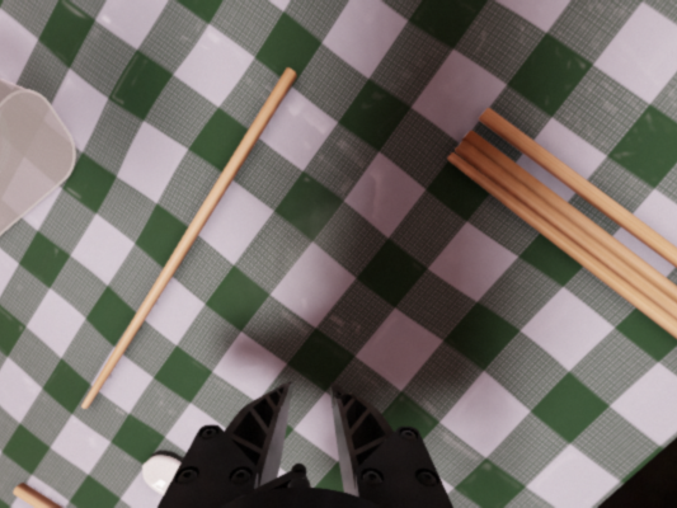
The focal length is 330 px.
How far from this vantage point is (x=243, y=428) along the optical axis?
0.405 feet

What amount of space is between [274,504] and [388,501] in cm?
3.5

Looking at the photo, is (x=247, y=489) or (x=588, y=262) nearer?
(x=247, y=489)

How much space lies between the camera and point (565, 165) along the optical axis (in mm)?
166

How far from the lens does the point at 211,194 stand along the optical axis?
7.01 inches

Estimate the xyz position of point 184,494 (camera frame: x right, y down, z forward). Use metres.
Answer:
(-0.040, 0.062, 0.082)

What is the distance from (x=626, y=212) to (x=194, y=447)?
0.682ft

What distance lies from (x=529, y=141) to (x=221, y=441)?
0.18 meters

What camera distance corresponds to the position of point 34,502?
0.681 feet

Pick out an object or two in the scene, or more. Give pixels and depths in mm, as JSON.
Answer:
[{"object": "wooden chopstick", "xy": [107, 370], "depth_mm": 194}]

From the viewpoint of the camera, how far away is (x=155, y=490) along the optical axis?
19.8 centimetres

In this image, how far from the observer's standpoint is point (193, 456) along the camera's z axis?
3.72 inches

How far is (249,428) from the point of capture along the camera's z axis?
0.13 m

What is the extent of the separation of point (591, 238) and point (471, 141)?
0.242 ft

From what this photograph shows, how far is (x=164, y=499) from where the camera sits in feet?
0.26

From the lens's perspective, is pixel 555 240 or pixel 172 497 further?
pixel 555 240

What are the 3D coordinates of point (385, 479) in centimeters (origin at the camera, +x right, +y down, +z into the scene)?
(1.2, 6.1, 9.1)

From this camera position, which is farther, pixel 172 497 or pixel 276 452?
pixel 276 452
